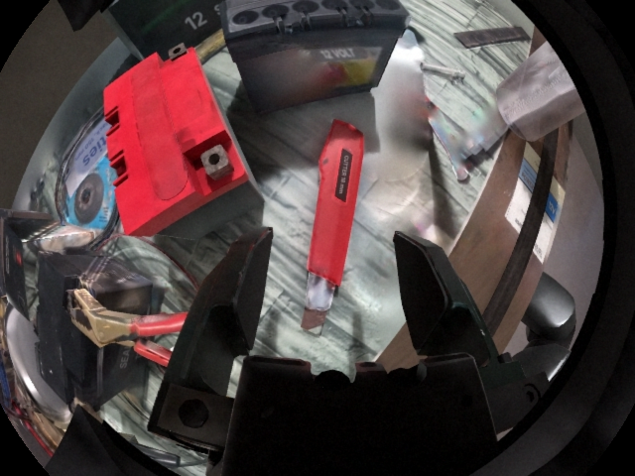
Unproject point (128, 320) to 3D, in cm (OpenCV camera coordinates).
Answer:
(-8.8, 3.9, 8.7)

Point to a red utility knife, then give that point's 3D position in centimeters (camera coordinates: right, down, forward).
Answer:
(333, 213), at (1.1, -1.7, 17.3)

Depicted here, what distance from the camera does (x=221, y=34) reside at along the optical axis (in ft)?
0.626

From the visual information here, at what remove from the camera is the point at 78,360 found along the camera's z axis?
91 millimetres

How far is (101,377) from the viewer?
0.374ft

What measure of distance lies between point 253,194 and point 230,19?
0.369 ft

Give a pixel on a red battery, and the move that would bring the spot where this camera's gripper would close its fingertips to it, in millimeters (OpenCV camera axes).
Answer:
(201,129), offset (-64, -50, -8)

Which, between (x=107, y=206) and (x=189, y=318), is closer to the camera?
(x=189, y=318)

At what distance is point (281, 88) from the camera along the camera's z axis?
0.155 meters

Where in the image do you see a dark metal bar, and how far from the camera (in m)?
(476, 38), 0.210 m

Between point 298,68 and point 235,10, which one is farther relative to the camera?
point 298,68

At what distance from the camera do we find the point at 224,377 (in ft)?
0.204

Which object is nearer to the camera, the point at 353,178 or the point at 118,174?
the point at 118,174

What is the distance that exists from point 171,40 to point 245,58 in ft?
0.498

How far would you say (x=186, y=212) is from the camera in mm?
116

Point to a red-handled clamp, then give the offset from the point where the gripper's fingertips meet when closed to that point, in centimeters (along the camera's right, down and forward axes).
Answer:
(87,320), offset (-12.5, 4.4, -2.8)

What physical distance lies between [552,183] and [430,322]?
30.8cm

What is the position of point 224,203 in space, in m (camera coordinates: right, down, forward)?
(-0.055, -0.020, 0.140)

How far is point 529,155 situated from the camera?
0.204 m

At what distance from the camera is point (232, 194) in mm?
133

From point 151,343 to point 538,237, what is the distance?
0.353m
